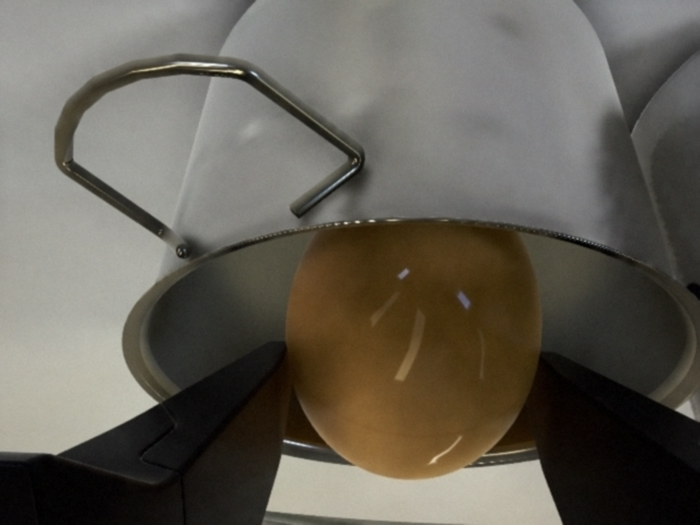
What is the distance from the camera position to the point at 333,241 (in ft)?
0.297

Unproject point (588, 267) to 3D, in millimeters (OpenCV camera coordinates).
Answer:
(54, 1, 133)

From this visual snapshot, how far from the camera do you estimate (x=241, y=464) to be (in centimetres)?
7.8

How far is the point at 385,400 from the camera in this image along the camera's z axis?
0.290 feet

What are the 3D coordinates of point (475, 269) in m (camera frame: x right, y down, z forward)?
(0.018, 0.001, 0.084)

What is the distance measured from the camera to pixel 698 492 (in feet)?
0.202

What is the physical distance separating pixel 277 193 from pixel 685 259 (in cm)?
8.3

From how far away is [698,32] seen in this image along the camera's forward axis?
11.9 centimetres

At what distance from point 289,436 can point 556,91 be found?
0.093 m

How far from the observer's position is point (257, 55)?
9.8 centimetres

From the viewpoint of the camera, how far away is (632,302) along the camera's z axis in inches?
4.52

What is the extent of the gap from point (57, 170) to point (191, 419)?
4.64 inches

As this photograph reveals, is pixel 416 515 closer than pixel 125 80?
No

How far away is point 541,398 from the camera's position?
0.101 meters

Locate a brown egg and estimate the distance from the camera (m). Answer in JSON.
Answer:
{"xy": [424, 366], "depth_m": 0.085}

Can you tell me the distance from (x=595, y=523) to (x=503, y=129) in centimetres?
5.6

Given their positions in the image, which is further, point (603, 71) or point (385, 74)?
point (603, 71)

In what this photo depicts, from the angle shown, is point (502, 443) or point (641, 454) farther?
point (502, 443)
